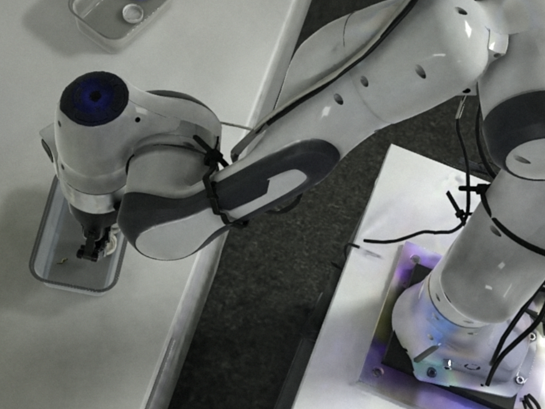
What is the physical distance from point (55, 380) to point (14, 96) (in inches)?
17.18

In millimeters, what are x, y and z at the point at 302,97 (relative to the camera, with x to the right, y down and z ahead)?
(27, -96, 862)

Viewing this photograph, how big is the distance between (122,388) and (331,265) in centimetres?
118.4

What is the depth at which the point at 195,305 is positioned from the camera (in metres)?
1.727

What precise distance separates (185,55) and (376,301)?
0.484 m

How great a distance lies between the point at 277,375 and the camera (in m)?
2.197

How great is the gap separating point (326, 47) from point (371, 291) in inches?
27.35

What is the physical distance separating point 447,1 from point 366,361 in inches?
28.96

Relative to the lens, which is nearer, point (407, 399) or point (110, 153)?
point (110, 153)

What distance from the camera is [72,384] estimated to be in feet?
3.967

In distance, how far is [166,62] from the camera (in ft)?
4.794

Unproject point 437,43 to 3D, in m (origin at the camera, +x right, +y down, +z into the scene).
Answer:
(0.140, -0.137, 0.813)

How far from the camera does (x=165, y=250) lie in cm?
97.8

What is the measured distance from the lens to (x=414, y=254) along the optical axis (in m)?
1.524

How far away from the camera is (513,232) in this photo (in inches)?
41.35

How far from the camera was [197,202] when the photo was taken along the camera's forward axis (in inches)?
36.75

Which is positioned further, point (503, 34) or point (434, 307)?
point (434, 307)

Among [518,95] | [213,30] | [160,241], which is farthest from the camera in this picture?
[213,30]

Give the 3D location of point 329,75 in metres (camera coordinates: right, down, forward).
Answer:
(0.050, -0.115, 0.848)

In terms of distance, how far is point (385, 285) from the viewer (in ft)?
4.940

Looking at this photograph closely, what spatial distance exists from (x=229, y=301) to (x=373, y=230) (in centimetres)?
78.7

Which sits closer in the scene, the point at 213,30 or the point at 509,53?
the point at 509,53

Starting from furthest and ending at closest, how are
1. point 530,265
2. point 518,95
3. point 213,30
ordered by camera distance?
point 213,30 > point 530,265 > point 518,95
